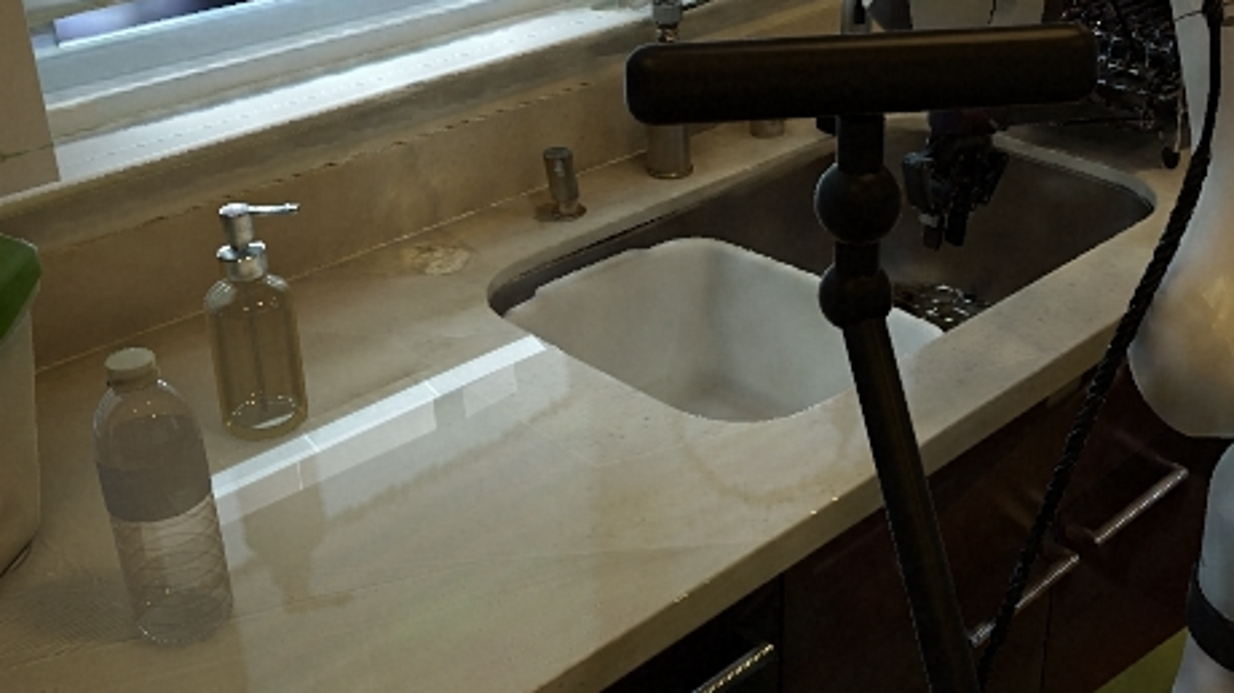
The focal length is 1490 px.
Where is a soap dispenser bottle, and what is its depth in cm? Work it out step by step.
Position in the image: (244, 322)
Edges: (245, 281), (268, 438)
Size in the image = √((268 − 245)² + (438 − 281)²) = 159 px
Physical size ≈ 13.2 cm
Depth = focal length × physical size / size in the image = 1490 × 13.2 / 159 = 123.7 cm
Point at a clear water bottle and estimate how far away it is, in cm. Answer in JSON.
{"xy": [164, 595], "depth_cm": 95.6}
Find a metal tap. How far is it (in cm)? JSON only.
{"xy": [670, 4], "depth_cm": 161.2}
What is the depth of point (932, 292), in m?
1.917
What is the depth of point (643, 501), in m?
1.116
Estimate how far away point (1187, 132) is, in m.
1.792
